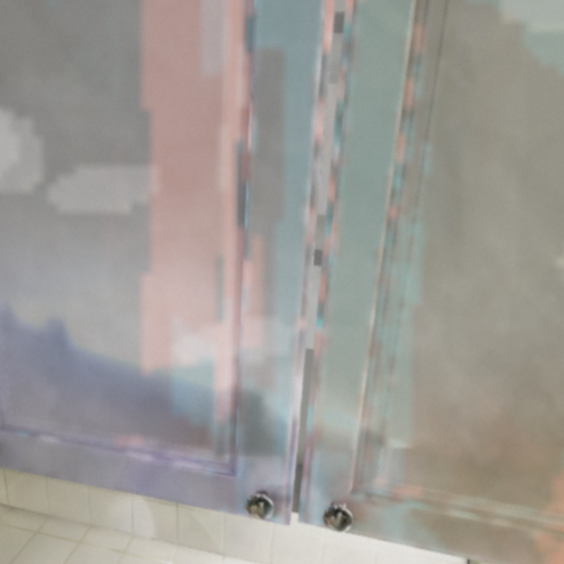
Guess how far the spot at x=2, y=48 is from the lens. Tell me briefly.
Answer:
34.6 cm or so.
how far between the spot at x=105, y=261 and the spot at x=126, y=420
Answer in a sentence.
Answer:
The distance is about 18.7 cm.
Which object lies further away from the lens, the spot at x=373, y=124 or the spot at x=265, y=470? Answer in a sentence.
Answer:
The farther one is the spot at x=265, y=470.
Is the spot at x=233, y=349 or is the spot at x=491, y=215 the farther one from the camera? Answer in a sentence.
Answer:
The spot at x=233, y=349 lies farther out.
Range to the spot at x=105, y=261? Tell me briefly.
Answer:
Depth: 39.6 cm.
